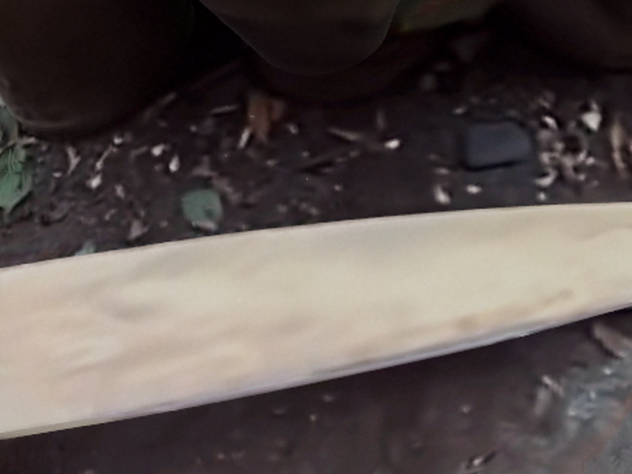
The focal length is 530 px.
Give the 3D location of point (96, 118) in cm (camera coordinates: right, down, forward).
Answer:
(-18.4, -10.4, 41.5)

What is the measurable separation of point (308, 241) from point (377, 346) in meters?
0.057

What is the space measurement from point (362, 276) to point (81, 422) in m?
0.137

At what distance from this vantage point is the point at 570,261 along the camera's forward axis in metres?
0.285

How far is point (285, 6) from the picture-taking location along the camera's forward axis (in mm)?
301

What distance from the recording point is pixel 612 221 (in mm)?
316

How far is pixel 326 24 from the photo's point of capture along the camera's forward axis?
326 millimetres

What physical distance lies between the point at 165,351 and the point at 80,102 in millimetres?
287

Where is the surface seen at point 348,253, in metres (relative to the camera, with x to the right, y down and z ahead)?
(0.015, 0.008, 0.245)

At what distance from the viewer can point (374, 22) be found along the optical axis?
13.83 inches

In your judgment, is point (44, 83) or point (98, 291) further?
point (44, 83)

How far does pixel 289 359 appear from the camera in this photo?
0.211 metres

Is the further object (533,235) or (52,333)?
(533,235)

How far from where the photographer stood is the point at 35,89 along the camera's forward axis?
37.3cm

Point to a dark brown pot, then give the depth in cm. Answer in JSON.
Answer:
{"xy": [44, 30], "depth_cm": 32.7}

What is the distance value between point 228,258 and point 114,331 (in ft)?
0.191

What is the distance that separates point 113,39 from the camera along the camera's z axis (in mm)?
373

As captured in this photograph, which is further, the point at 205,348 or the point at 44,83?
the point at 44,83
